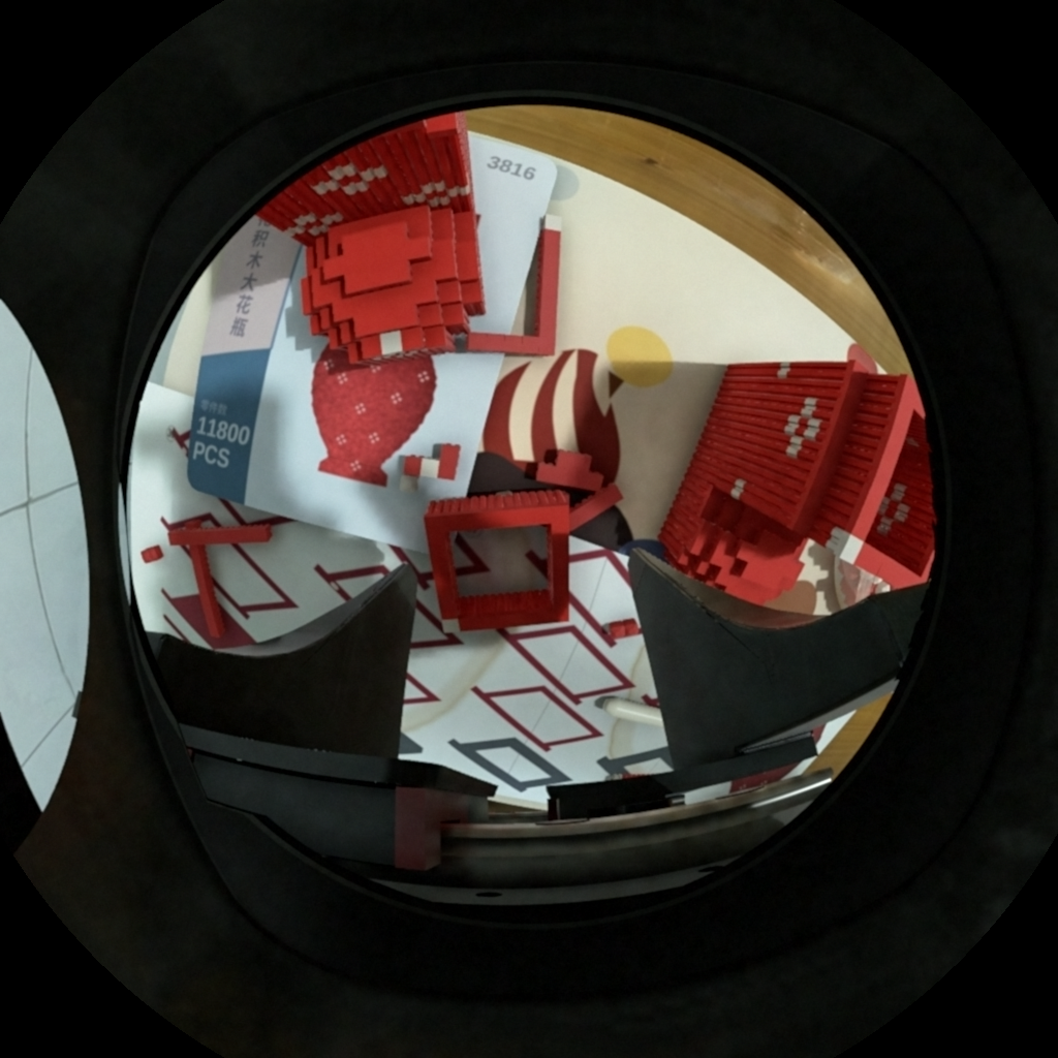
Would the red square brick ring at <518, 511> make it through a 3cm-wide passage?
No
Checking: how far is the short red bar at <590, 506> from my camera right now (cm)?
17.8cm
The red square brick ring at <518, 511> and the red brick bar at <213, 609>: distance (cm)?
18.2cm
